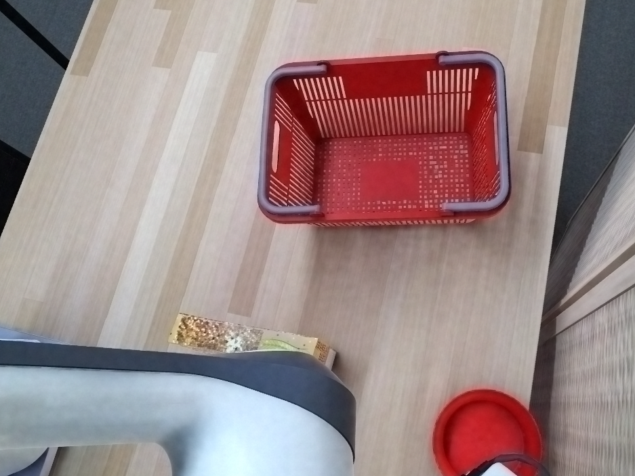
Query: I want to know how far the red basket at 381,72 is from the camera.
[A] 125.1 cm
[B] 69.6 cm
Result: B
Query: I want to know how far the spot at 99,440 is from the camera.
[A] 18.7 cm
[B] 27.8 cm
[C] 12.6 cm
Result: B
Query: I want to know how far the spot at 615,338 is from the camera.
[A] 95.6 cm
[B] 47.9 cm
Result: B
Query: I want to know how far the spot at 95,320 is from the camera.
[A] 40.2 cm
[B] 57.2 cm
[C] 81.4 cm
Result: C
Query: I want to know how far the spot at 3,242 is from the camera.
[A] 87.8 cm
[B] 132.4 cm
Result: A
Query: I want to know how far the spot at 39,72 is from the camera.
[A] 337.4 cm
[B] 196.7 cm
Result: B
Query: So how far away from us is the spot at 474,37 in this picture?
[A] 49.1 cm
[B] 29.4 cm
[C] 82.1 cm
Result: C
